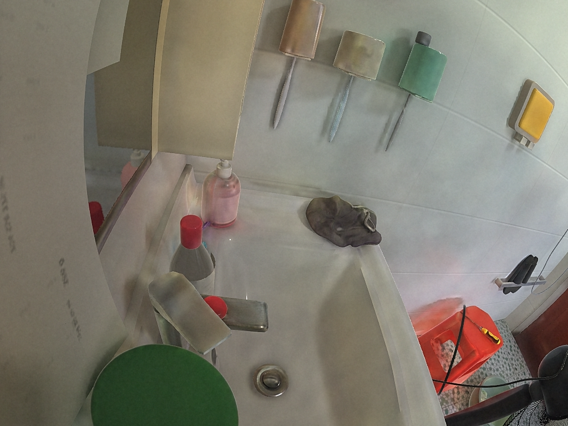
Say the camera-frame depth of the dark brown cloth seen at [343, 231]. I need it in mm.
614 mm

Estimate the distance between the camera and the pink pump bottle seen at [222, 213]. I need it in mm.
534 mm

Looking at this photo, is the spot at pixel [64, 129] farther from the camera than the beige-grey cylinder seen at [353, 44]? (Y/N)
N

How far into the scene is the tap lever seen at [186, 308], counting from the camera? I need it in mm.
238 mm

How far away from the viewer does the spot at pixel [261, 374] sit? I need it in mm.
460 mm

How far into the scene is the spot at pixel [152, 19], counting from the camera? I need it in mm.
199 mm

